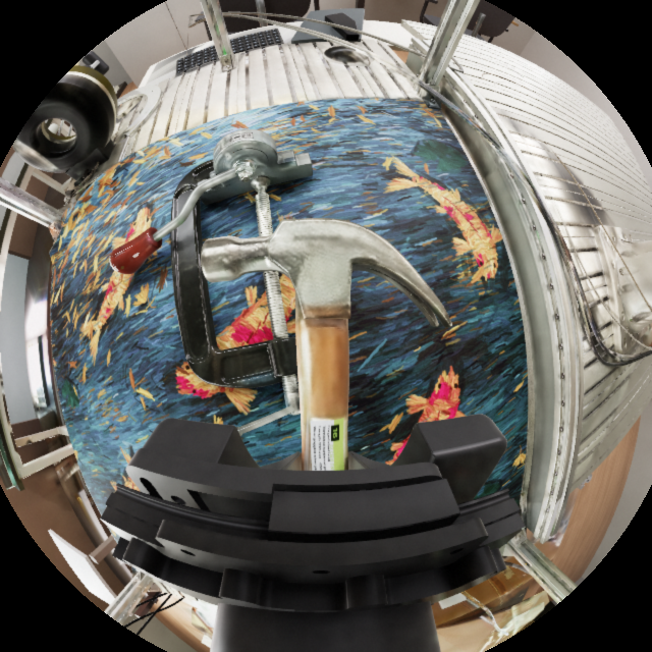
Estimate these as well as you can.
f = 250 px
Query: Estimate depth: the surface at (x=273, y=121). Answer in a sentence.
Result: Relative to the camera, the surface at (x=273, y=121) sits at a depth of 0.290 m.
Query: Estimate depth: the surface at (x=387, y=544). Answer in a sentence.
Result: Relative to the camera, the surface at (x=387, y=544) sits at a depth of 0.023 m.
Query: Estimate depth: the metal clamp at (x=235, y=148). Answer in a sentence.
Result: Relative to the camera, the metal clamp at (x=235, y=148) sits at a depth of 0.200 m.
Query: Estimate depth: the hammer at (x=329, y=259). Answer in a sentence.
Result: Relative to the camera, the hammer at (x=329, y=259) sits at a depth of 0.119 m.
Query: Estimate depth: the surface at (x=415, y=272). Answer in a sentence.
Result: Relative to the camera, the surface at (x=415, y=272) sits at a depth of 0.117 m.
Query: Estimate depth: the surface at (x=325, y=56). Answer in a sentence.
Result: Relative to the camera, the surface at (x=325, y=56) sits at a depth of 0.297 m.
